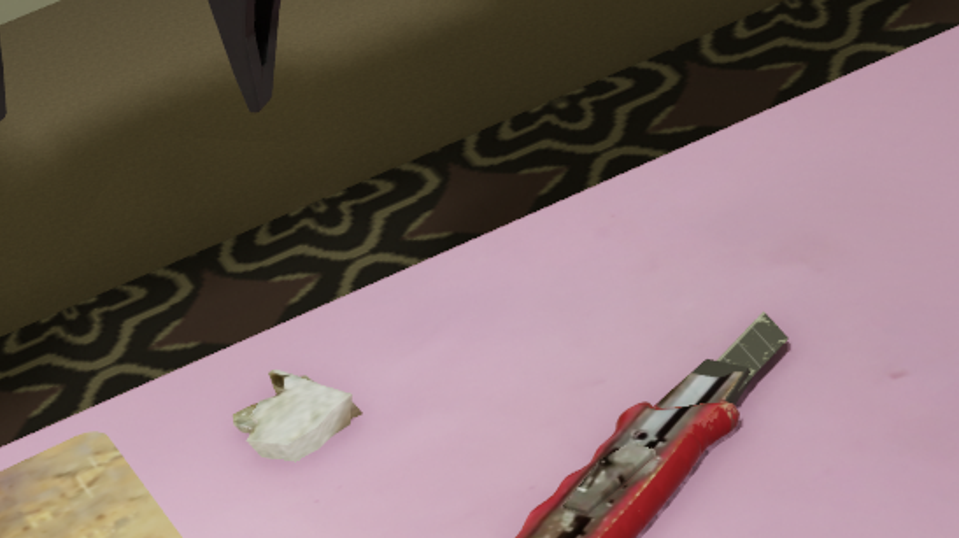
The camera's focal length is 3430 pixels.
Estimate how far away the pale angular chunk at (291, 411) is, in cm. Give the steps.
Actual span ≈ 3.6 cm
Edge pixels: (250, 446), (325, 385)
Span in the image = √((325 − 250)² + (446 − 385)²) = 97 px
Depth = focal length × actual span / span in the image = 3430 × 3.6 / 97 = 127.3 cm
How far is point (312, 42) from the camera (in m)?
3.01
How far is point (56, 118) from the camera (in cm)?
299.7
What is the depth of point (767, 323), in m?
1.25
